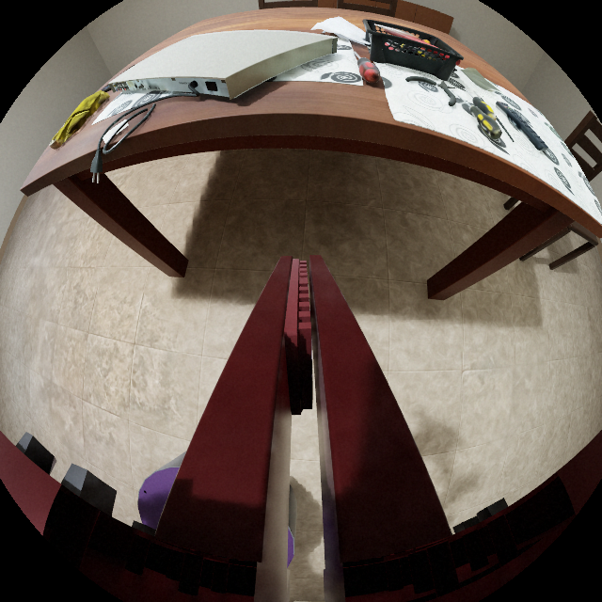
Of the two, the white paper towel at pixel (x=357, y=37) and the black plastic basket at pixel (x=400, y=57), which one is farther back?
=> the white paper towel
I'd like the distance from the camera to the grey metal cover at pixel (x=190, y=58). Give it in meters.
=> 0.221 m
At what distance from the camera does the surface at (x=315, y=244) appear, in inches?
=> 41.2 in
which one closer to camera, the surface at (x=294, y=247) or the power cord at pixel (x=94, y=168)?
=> the power cord at pixel (x=94, y=168)
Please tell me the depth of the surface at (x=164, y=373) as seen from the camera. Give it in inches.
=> 35.7 in
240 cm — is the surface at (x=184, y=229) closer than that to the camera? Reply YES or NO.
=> YES
